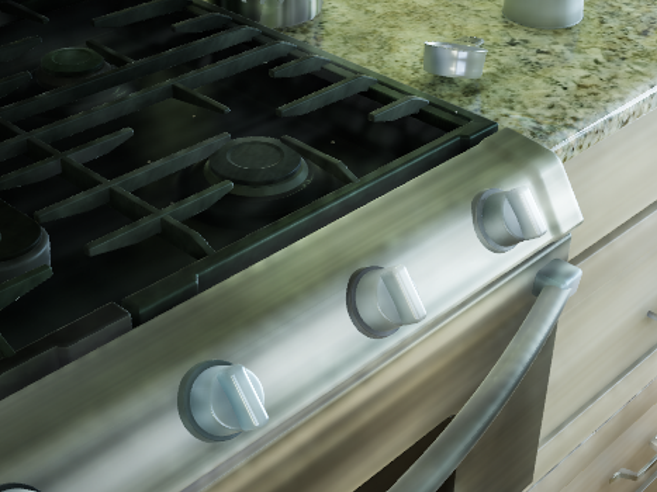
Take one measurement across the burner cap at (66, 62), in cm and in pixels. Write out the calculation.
Physical size: about 5.6 cm
Endpoints: (41, 62), (103, 62)
Size in the image = 103 - 41 = 62 px
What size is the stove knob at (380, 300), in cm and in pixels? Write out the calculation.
Physical size: about 4.2 cm
Endpoints: (357, 307), (417, 290)
Size in the image = sqrt((417 - 357)^2 + (307 - 290)^2) = 62 px
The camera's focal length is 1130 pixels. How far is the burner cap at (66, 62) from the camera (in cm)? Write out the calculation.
Distance = focal length * physical size / size in the image = 1130 * 5.6 / 62 = 102.1 cm
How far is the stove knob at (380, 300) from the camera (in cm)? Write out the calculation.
Distance = focal length * physical size / size in the image = 1130 * 4.2 / 62 = 76.5 cm
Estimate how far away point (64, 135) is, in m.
0.884
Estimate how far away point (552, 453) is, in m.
1.303
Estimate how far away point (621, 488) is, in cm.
158.6
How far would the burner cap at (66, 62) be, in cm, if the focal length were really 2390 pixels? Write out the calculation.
Distance = focal length * physical size / size in the image = 2390 * 5.6 / 62 = 215.9 cm
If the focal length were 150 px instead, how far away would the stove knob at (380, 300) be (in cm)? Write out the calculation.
Distance = focal length * physical size / size in the image = 150 * 4.2 / 62 = 10.2 cm
